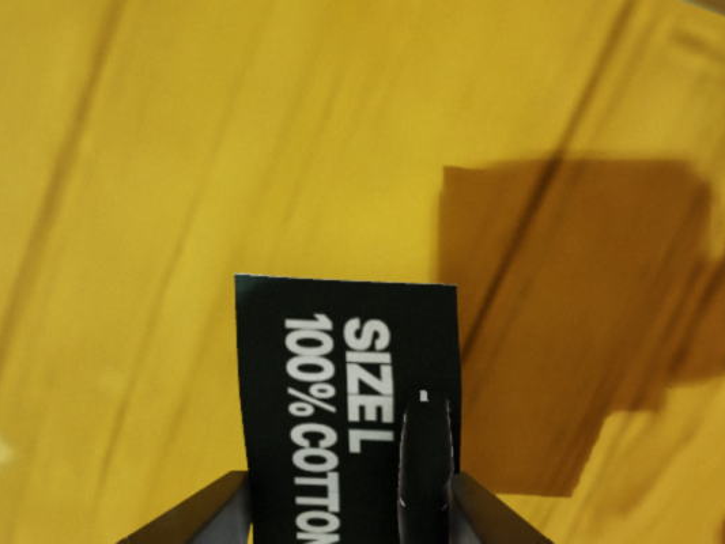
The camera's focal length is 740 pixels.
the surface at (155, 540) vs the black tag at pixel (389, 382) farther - the black tag at pixel (389, 382)
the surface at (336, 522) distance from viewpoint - 153 millimetres
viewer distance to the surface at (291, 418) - 144 millimetres
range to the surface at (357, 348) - 140 millimetres
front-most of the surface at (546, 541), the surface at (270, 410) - the surface at (546, 541)
